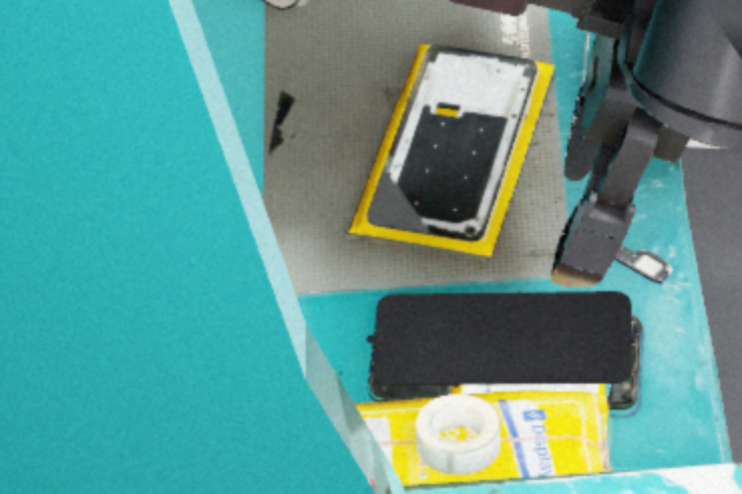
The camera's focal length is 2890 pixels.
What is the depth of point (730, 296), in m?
2.26
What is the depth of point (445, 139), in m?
1.89
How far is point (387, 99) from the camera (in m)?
1.93
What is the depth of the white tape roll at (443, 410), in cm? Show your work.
Actual size ≈ 4.9 cm
Edges: (416, 433), (500, 433)
Size in the image = 500 - 416 = 84 px
Distance = focal length · actual size / size in the image = 2890 · 4.9 / 84 = 168.6 cm
